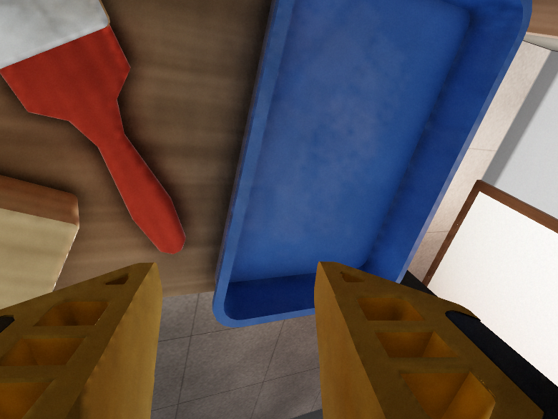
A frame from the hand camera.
Estimate, in the real 3D scene, the distance from the spot at pixel 134,2 to the blue plastic tray at 342,146.
(A) 6 inches
(B) 10 inches
-> (A) 6 inches
What's the distance to the spot at pixel 134,2 from the camera position?
(A) 15 inches
(B) 6 inches
(C) 10 inches
(D) 4 inches
-> (B) 6 inches
camera to the blue plastic tray at 342,146 distance pls
(A) 10 inches
(B) 20 inches
(C) 40 inches
(D) 5 inches
-> (A) 10 inches
Need depth of the spot at pixel 45,283 from the camera.
(A) 7 inches
(B) 5 inches
-> (A) 7 inches
I'd like the distance from the camera to the spot at pixel 428,209.
(A) 11 inches
(B) 24 inches
-> (A) 11 inches
I want the one farther from the camera, the spot at pixel 383,101 or the spot at pixel 325,364.
(A) the spot at pixel 383,101
(B) the spot at pixel 325,364
-> (A) the spot at pixel 383,101
